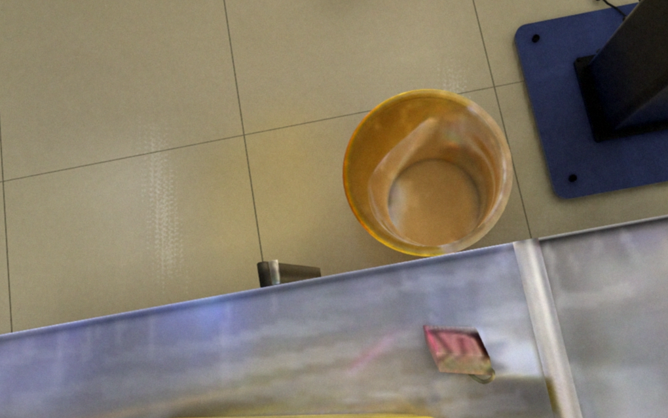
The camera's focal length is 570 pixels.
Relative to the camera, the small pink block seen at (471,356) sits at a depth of 43.8 centimeters.
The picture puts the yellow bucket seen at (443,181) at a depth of 128.0 centimeters.
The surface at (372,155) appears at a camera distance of 107.7 centimeters.
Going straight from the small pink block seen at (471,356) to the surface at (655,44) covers 80.8 centimeters.
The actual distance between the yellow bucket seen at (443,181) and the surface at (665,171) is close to 47.5 centimeters.
